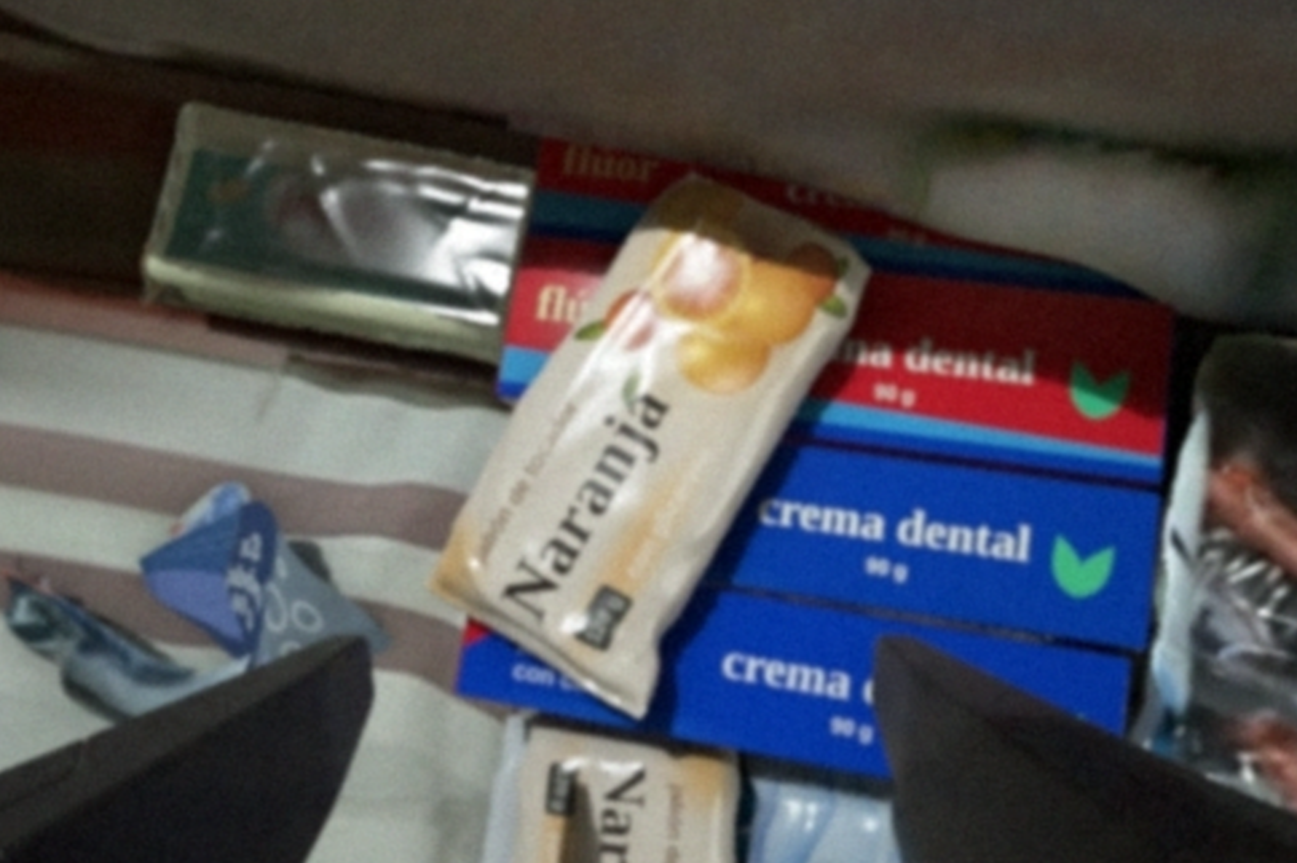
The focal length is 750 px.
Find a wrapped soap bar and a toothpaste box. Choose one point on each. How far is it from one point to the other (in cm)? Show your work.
Wrapped soap bar: pixel (448, 221), depth ≈ 22.9 cm
Toothpaste box: pixel (1051, 542), depth ≈ 16.8 cm
Gap across the image ≈ 17.8 cm
Depth gap = 22.9 − 16.8 = 6.1 cm
Total distance = √(gap across the image² + depth gap²) = √(17.8² + 6.1²) = 18.8 cm
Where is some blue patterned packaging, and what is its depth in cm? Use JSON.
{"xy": [218, 548], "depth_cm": 23.2}
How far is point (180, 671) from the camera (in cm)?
20.8
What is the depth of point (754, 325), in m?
0.156
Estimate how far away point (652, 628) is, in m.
0.155
